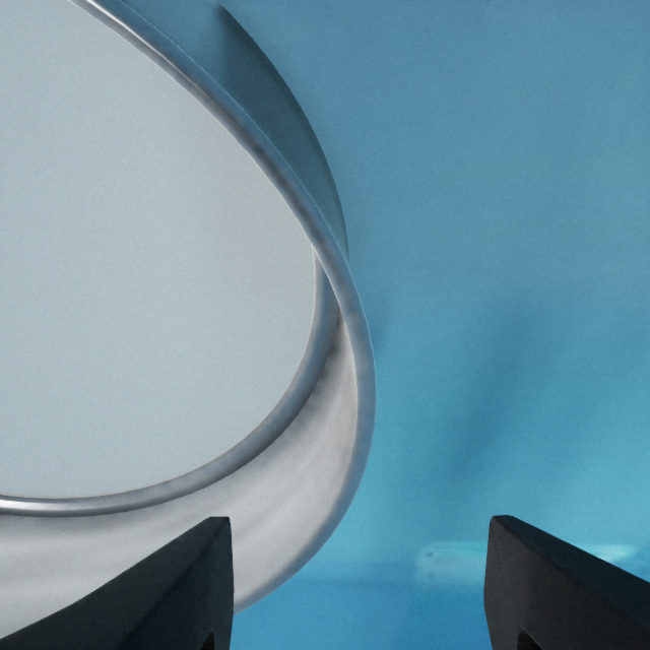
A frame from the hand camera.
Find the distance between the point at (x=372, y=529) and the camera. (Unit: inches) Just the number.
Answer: 7.1
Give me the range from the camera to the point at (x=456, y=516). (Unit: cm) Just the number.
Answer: 17.8
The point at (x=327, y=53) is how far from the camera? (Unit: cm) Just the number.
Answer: 10.5
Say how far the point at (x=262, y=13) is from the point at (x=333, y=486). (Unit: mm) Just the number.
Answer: 80
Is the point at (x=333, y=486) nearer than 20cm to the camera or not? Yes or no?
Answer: Yes.
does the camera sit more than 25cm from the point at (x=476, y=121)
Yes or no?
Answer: No.
